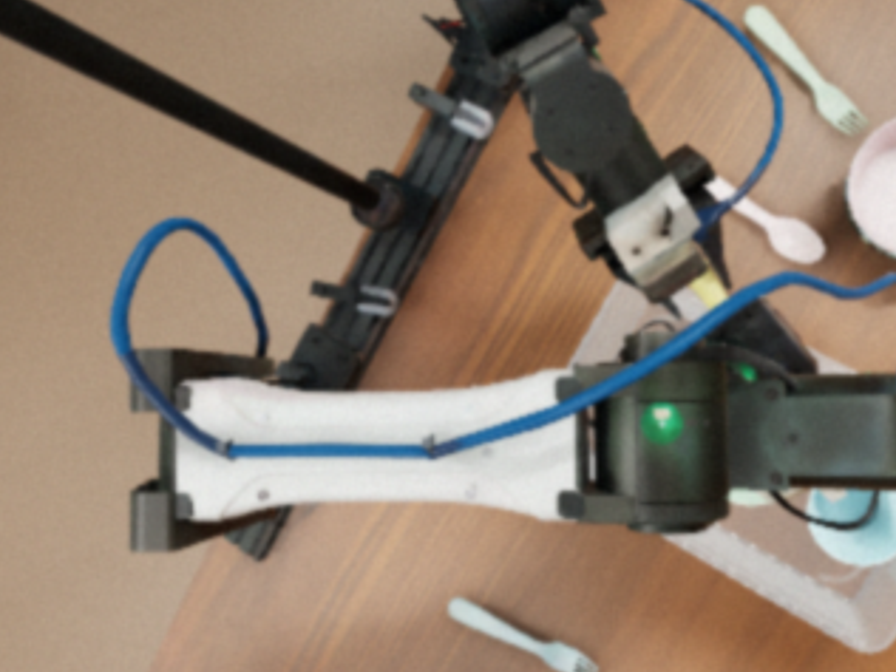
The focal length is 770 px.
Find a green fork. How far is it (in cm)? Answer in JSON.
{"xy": [761, 26], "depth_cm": 70.7}
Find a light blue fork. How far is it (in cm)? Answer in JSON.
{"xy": [568, 656], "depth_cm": 72.6}
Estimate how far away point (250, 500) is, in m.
0.337
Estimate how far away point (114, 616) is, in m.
1.756
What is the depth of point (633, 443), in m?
0.315
